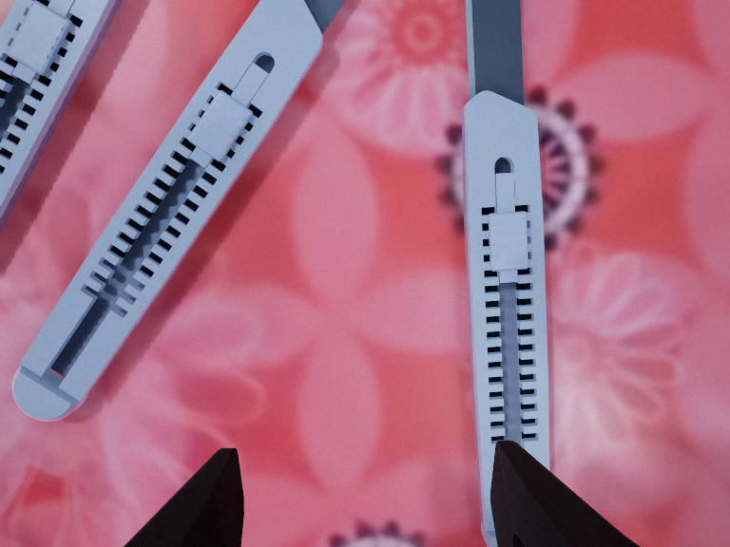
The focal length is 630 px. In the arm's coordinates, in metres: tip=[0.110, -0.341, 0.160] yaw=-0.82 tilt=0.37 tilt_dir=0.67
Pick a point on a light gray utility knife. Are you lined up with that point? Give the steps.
Light gray utility knife: at (505, 327)
Where the gripper would land: (350, 345)
Gap right in the image ≈ 0.050 m
Gap up in the image ≈ 0.005 m
Image right, in the arm's axes = (cos(yaw), sin(yaw)) = (cos(-0.82), sin(-0.82)) = (0.682, -0.731)
Image up, in the arm's axes = (-sin(yaw), cos(yaw)) = (0.731, 0.682)
Move = gap right × image right + gap up × image up = 0.050 × (0.682, -0.731) + 0.005 × (0.731, 0.682) = (0.038, -0.033) m
Target = tip + move = (0.110, -0.341) + (0.038, -0.033) = (0.148, -0.374) m
Length of the move = √(0.038² + (-0.033)²) = 0.050 m
Lined up (within 0.02 m)? 0.050 ≥ 0.02, so no
